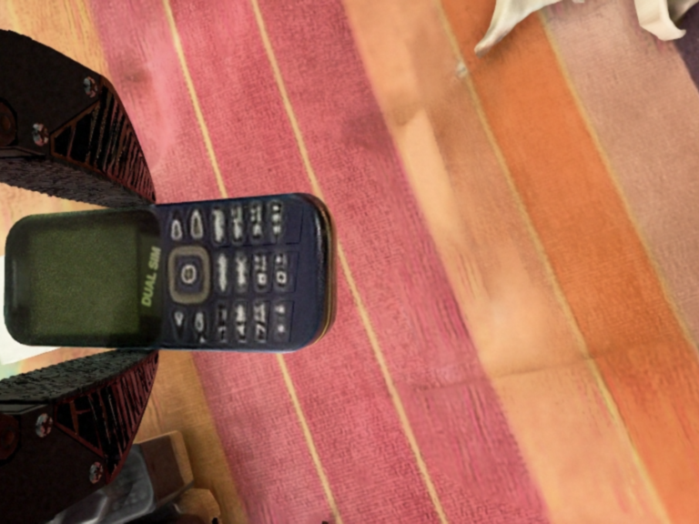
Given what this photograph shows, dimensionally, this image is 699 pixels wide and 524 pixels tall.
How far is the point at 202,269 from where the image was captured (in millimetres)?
176

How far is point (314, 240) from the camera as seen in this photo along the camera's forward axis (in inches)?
6.55

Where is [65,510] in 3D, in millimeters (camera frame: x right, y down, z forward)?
(-111, 97, 231)

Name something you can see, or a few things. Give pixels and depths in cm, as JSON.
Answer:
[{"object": "dark keypad phone", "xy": [86, 257], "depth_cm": 18.9}]

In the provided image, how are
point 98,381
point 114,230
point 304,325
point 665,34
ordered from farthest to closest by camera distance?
point 665,34 → point 114,230 → point 304,325 → point 98,381

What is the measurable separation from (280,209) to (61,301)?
8.0 cm

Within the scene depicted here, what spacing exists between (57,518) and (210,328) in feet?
0.406

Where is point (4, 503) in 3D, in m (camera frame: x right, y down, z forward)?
(-0.065, 0.045, 0.111)

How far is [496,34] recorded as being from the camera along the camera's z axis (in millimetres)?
246

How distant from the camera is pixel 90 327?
0.186 m

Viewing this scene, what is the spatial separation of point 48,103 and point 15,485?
0.078 m

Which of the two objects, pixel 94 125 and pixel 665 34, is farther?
pixel 665 34

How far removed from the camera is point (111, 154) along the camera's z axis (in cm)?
15.2

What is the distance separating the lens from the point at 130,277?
0.600 feet

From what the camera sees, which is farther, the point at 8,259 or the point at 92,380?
the point at 8,259

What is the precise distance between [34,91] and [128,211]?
66 mm

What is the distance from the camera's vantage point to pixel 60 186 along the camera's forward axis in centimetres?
15.6

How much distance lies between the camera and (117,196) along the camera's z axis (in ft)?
0.550
